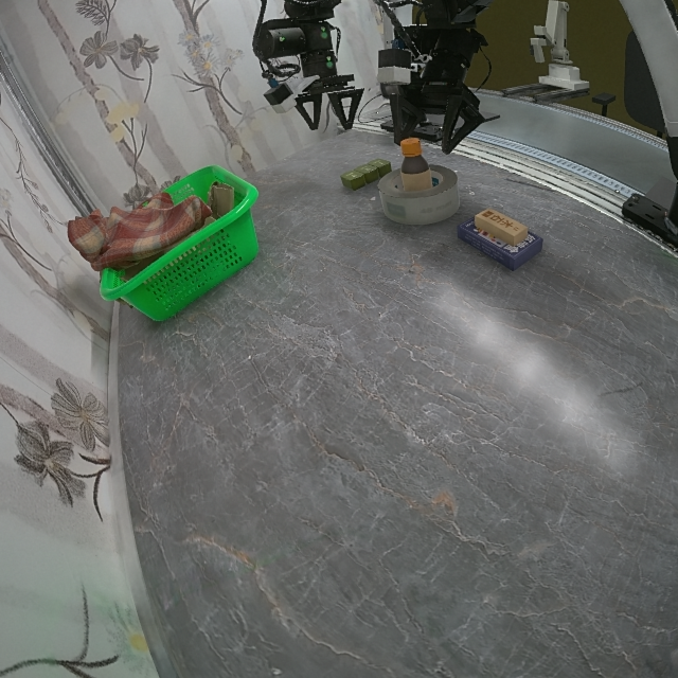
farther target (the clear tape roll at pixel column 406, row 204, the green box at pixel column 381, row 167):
The green box
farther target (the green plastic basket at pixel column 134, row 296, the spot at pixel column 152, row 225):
The spot at pixel column 152, row 225
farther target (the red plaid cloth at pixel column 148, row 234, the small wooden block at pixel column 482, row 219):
The red plaid cloth
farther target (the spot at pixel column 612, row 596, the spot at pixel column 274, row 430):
The spot at pixel column 274, row 430
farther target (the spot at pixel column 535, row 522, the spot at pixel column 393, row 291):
The spot at pixel column 393, row 291
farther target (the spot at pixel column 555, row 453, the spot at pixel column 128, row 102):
The spot at pixel column 128, row 102
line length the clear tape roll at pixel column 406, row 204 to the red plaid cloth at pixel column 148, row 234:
403 mm
